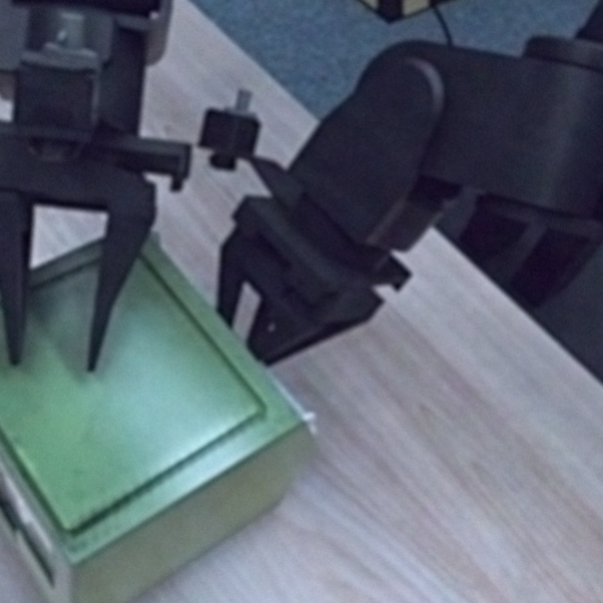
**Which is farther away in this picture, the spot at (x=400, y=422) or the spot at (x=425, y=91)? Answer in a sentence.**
Of the spot at (x=400, y=422) and the spot at (x=425, y=91), the one sitting further away is the spot at (x=400, y=422).

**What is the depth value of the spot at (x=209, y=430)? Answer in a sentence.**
The distance between the camera and the spot at (x=209, y=430) comes out to 36.5 cm.

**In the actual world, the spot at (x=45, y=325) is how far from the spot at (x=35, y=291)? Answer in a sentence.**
Taking depth into account, the spot at (x=45, y=325) and the spot at (x=35, y=291) are 2.2 cm apart.

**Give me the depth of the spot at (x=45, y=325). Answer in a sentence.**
The camera is separated from the spot at (x=45, y=325) by 37.8 cm.

